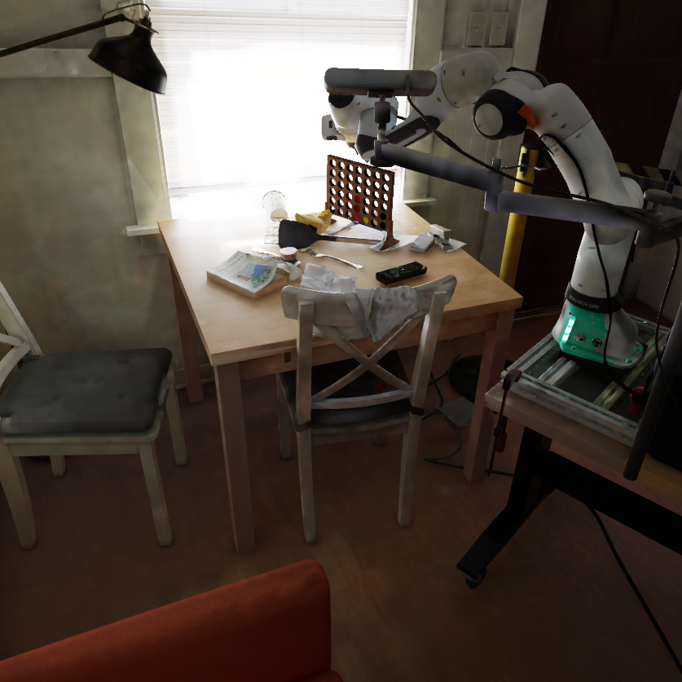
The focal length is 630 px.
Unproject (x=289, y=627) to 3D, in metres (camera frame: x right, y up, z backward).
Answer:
(-0.085, -0.485, -1.070)

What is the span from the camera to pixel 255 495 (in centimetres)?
215.5

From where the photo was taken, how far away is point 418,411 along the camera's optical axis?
1793 mm

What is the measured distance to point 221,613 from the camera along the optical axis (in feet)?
3.360

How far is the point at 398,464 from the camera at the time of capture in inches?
89.73

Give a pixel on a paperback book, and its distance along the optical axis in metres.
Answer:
(233, 270), 1.861 metres

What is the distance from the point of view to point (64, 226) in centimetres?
219.4

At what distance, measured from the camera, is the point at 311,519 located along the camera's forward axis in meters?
1.937

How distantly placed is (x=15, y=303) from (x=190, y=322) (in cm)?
56.8

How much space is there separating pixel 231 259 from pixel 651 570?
160.2 centimetres

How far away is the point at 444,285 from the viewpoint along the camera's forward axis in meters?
1.523

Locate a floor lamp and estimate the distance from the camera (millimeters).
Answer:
[121,50], 1713 millimeters

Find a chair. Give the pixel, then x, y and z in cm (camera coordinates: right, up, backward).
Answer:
(112, 393), at (-63.2, -14.7, -182.5)

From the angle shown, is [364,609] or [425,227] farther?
[425,227]

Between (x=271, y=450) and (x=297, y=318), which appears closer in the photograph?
(x=297, y=318)

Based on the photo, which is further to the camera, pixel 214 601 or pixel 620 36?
pixel 620 36

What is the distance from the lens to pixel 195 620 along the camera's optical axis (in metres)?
1.017

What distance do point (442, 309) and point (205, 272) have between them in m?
0.748

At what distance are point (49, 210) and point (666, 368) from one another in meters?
1.921

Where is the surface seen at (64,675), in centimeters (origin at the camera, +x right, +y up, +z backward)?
(-40.9, -50.0, -97.1)
